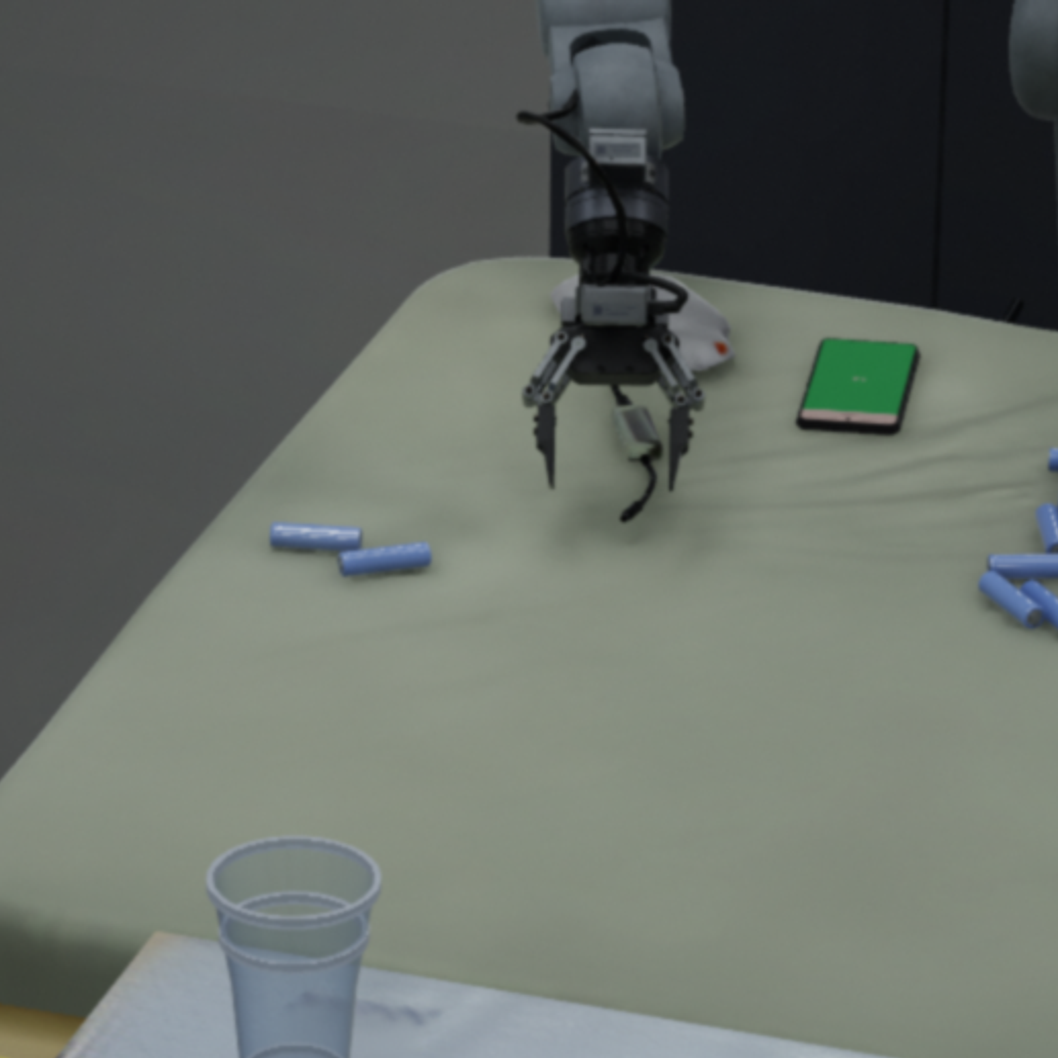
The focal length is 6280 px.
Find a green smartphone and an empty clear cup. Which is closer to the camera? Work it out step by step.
Green smartphone: pixel (878, 400), depth: about 477.2 cm
Empty clear cup: pixel (318, 909), depth: about 332.1 cm
Compare the depths: 332.1 < 477.2
Closer: empty clear cup
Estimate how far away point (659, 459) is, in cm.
468.3
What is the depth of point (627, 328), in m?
4.527
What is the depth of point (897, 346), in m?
4.864
